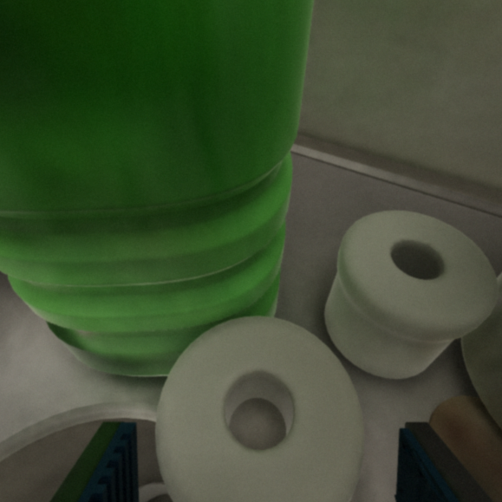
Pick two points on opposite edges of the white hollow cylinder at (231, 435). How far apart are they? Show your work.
Real span: about 5.4 cm
Endpoints: (155, 435), (363, 435)
Span in pixels = 363 - 155 = 208 px
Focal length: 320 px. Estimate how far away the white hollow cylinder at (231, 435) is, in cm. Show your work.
Distance = focal length * real span / span in pixels = 320 * 5.4 / 208 = 8.3 cm
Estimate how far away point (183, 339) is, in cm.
11.7
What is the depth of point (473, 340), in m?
0.14
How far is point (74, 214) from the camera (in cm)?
7.0
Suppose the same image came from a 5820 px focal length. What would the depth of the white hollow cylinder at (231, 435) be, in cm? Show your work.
Distance = focal length * real span / span in pixels = 5820 * 5.4 / 208 = 151.1 cm
